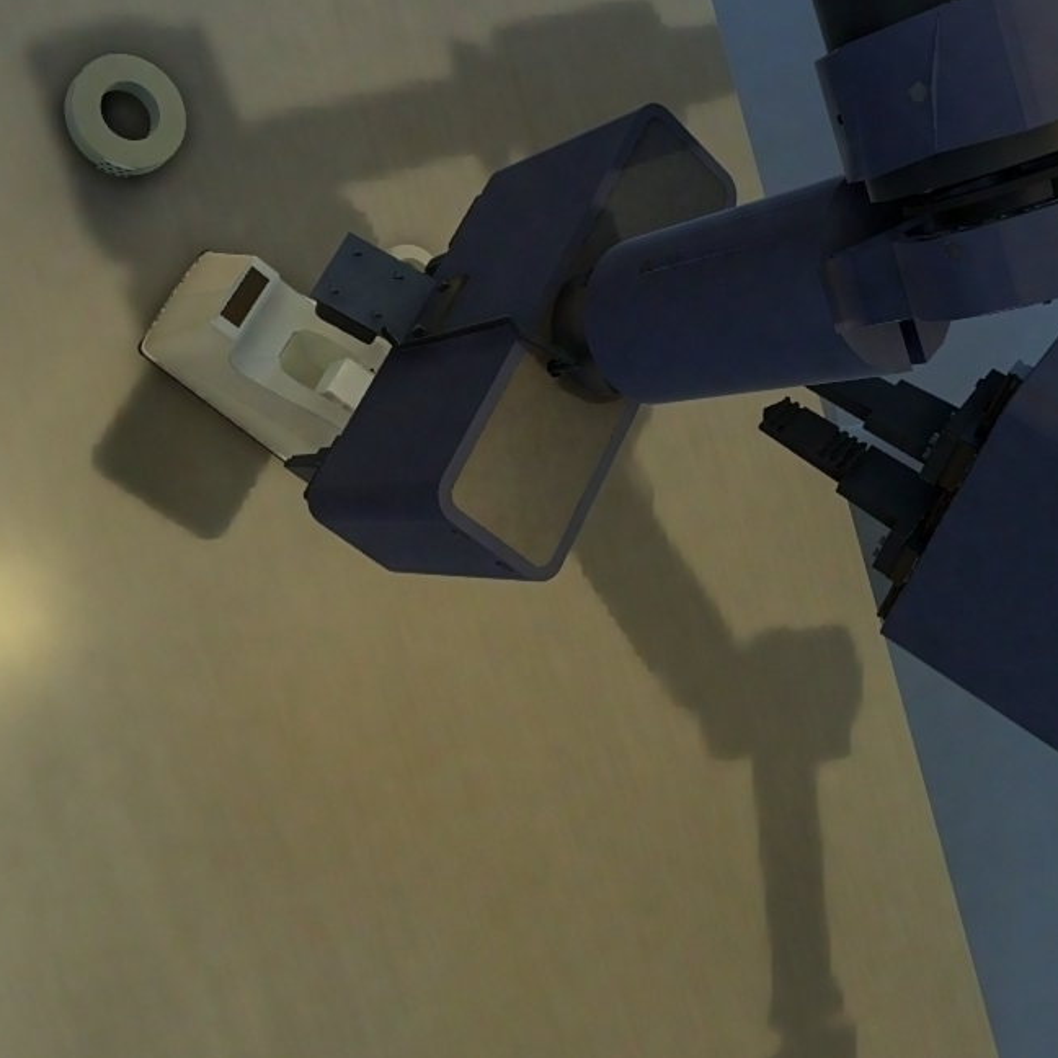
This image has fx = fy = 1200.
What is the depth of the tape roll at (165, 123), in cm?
51.0
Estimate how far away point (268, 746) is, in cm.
51.6
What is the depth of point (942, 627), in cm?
44.3
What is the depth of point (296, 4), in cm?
54.3
